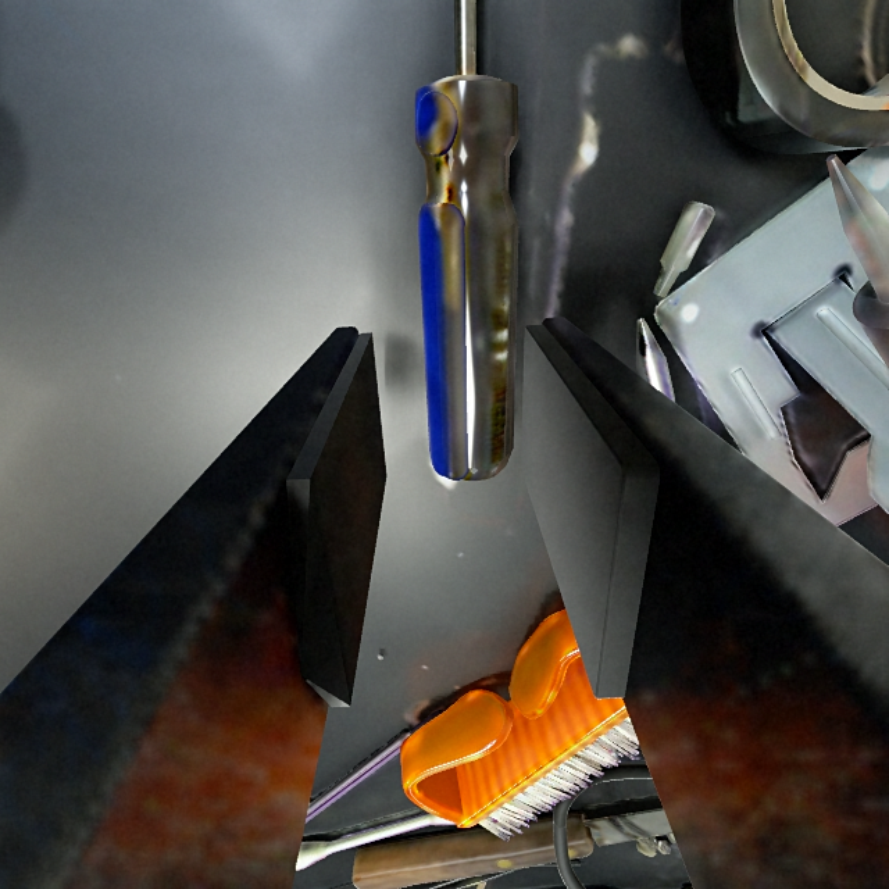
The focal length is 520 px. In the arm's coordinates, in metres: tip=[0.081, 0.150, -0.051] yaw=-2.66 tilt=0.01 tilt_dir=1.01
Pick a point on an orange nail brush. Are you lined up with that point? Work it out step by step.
Orange nail brush: pixel (496, 757)
Where the gripper would land: (452, 394)
Error right in the picture ≈ 0.010 m
Error up in the picture ≈ -0.118 m
Picture right, in the arm's axes = (cos(yaw), sin(yaw)) = (cos(-2.66), sin(-2.66)) = (-0.886, -0.463)
Picture up, in the arm's axes = (-sin(yaw), cos(yaw)) = (0.463, -0.886)
Move = error right × picture right + error up × picture up = 0.010 × (-0.886, -0.463) + (-0.118) × (0.463, -0.886) = (-0.063, 0.100) m
Target = tip + move = (0.081, 0.150) + (-0.063, 0.100) = (0.018, 0.250) m
Length of the move = √((-0.063)² + 0.100²) = 0.118 m
Lined up (within 0.02 m)? 0.118 ≥ 0.02, so no
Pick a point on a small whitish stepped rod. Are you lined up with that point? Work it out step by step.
Small whitish stepped rod: pixel (681, 256)
Where the gripper would land: (452, 394)
Error right in the picture ≈ 0.045 m
Error up in the picture ≈ 0.022 m
Picture right, in the arm's axes = (cos(yaw), sin(yaw)) = (cos(-2.66), sin(-2.66)) = (-0.886, -0.463)
Picture up, in the arm's axes = (-sin(yaw), cos(yaw)) = (0.463, -0.886)
Move = error right × picture right + error up × picture up = 0.045 × (-0.886, -0.463) + 0.022 × (0.463, -0.886) = (-0.030, -0.040) m
Target = tip + move = (0.081, 0.150) + (-0.030, -0.040) = (0.051, 0.110) m
Length of the move = √((-0.030)² + (-0.040)²) = 0.050 m
Lined up (within 0.02 m)? 0.050 ≥ 0.02, so no
